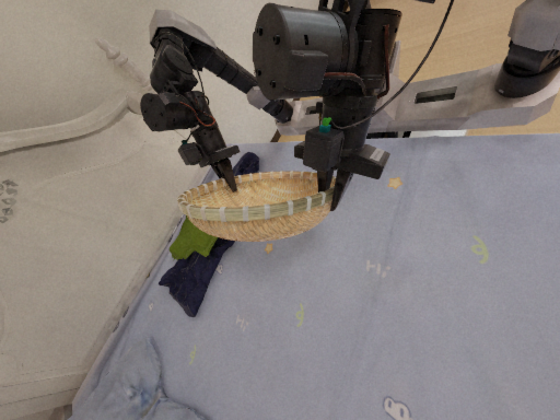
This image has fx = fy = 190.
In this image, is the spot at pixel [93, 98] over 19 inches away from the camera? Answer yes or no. Yes.
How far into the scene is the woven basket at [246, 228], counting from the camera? 9.1 inches.
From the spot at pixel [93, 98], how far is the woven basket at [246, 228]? 40.6 inches.
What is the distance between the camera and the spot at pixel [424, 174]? 19.1 inches.
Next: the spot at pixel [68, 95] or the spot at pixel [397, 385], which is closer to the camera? The spot at pixel [397, 385].
